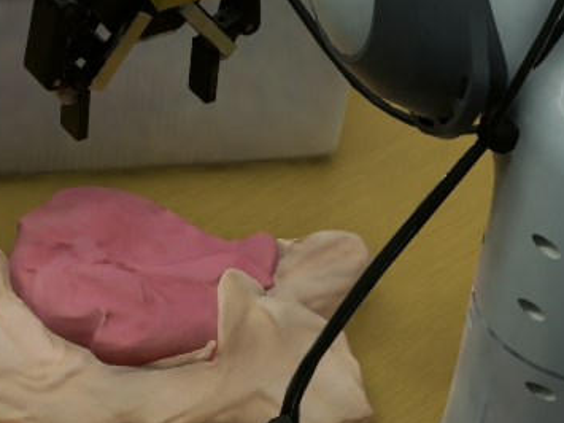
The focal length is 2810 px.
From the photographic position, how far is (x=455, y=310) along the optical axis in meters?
1.833

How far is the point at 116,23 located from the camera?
5.418 ft

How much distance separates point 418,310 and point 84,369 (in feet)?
0.817

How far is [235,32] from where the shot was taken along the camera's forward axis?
1.718 metres

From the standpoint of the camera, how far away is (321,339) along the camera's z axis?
118.1 cm

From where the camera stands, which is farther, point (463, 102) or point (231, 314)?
point (231, 314)

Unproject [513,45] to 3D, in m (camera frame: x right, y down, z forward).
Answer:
(0.090, -0.064, 1.091)

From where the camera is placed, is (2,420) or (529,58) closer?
(529,58)

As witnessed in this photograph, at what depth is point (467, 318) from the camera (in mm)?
1168

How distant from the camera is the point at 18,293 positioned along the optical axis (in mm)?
1751

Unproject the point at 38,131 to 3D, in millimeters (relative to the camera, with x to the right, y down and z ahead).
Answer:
(-163, -54, 1882)

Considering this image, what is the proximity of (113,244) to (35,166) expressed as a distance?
0.153m

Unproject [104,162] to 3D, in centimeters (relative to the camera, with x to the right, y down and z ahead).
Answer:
(-12.1, -3.3, 191.0)

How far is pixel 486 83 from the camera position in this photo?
3.563 feet

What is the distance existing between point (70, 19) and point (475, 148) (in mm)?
556

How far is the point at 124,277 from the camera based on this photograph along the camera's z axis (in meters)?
1.721

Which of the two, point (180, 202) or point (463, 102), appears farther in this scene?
point (180, 202)

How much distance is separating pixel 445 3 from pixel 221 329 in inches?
25.77

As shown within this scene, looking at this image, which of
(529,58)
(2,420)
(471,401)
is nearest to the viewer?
(529,58)

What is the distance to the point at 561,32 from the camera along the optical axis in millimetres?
1091

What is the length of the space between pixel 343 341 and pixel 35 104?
0.901 ft

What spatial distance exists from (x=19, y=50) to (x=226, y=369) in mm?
274

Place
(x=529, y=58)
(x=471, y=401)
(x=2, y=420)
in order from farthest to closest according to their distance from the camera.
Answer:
1. (x=2, y=420)
2. (x=471, y=401)
3. (x=529, y=58)
